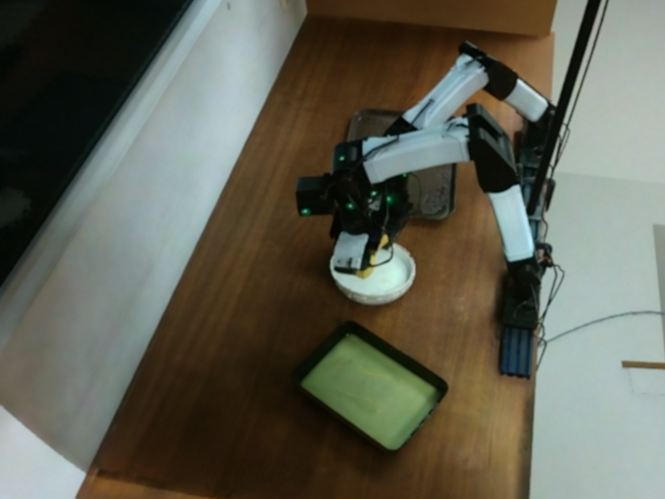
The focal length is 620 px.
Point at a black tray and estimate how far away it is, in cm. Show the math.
Position in the image: (355, 364)
Edge pixels: (318, 346), (424, 423)
Size in pixels = sqrt((424 - 318)^2 + (423 - 346)^2) = 131 px
Physical size: about 26.5 cm
Distance from the camera = focal length * physical size / size in pixels = 620 * 26.5 / 131 = 125.4 cm
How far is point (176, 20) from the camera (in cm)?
131.0
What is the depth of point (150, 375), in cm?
127.8
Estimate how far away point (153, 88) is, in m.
1.231
